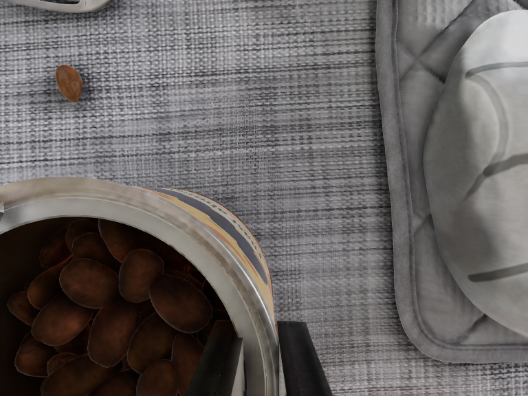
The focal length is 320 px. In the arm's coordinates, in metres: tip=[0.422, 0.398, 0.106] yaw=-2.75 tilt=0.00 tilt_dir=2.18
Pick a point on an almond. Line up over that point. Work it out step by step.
Almond: pixel (120, 312)
Where the gripper would land: (261, 332)
Error right in the image ≈ -0.039 m
Error up in the image ≈ 0.007 m
Image right, in the arm's axes = (cos(yaw), sin(yaw)) = (cos(-2.75), sin(-2.75)) = (-0.924, -0.382)
Image up, in the arm's axes = (-sin(yaw), cos(yaw)) = (0.382, -0.924)
Move = error right * image right + error up * image up = -0.039 * (-0.924, -0.382) + 0.007 * (0.382, -0.924) = (0.039, 0.008) m
New position = tip + move = (0.422, 0.398) + (0.039, 0.008) = (0.461, 0.406) m
Distance to move = sqrt(0.039^2 + 0.008^2) = 0.040 m
Lined up before the move (within 0.02 m)? 0.040 >= 0.02, so no
